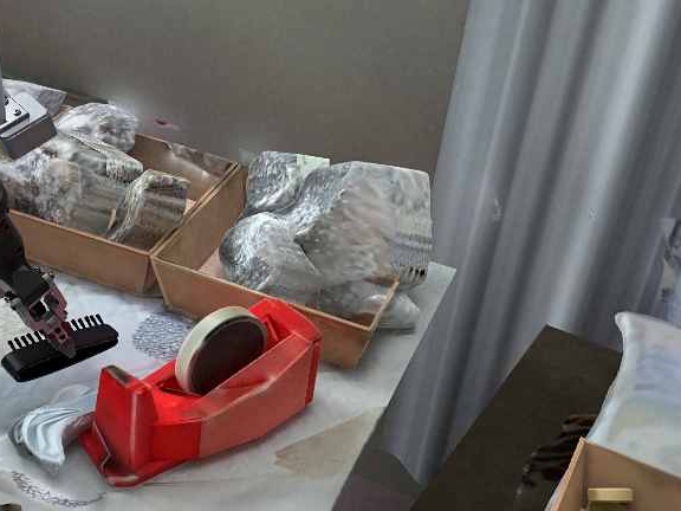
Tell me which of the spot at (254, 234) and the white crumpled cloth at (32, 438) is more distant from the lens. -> spot at (254, 234)
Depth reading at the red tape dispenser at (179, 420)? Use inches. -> 35.9
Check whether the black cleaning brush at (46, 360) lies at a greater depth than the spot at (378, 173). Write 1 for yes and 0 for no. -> 0
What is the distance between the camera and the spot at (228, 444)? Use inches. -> 37.5
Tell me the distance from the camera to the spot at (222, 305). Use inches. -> 43.2
